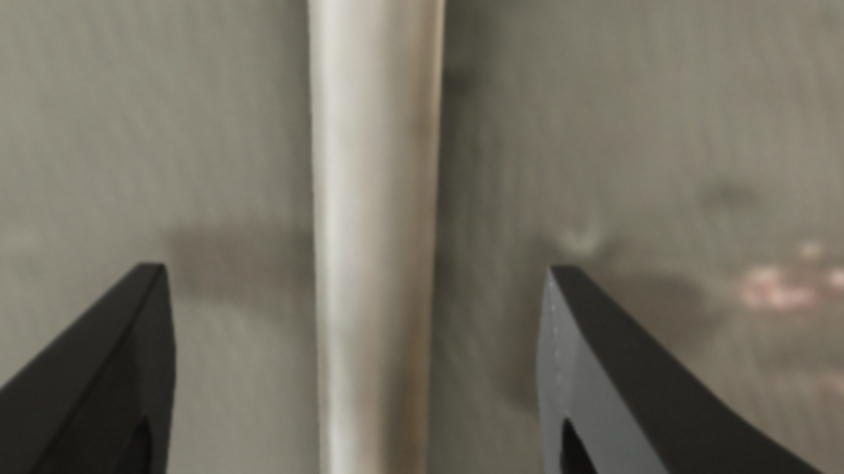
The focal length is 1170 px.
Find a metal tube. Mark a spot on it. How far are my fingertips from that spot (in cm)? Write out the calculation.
Where the fingertips would meet: at (356, 310), depth ≈ 11.8 cm
Metal tube: at (377, 79), depth ≈ 10.9 cm
Forward = object depth - fingertip depth = 10.9 - 11.8 = -0.9 cm
Right of the fingertips ≈ 0.2 cm
Down from the fingertips ≈ -2.3 cm
Straight-line distance = sqrt(forward^2 + right^2 + down^2) = sqrt((-0.9)^2 + 0.2^2 + (-2.3)^2) = 2.5 cm
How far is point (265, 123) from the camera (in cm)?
13.5
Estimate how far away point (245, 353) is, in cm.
15.5
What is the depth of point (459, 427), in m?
0.161
